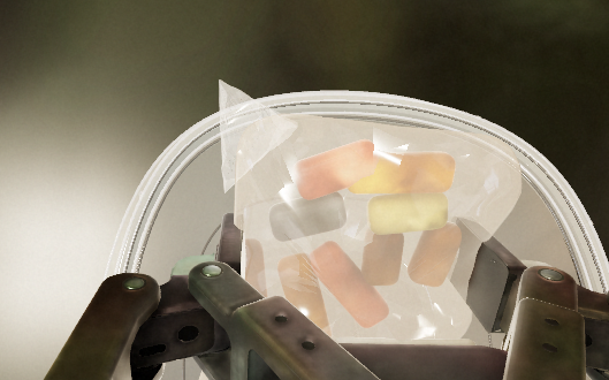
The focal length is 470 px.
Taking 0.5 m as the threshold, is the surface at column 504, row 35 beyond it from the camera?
No.
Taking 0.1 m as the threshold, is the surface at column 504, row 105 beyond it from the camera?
Yes.
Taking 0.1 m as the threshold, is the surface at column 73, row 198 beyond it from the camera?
Yes.
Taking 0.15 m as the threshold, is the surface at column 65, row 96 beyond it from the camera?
Yes.
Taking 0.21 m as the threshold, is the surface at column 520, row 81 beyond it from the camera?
Yes.
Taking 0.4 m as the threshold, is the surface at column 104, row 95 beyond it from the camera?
No.
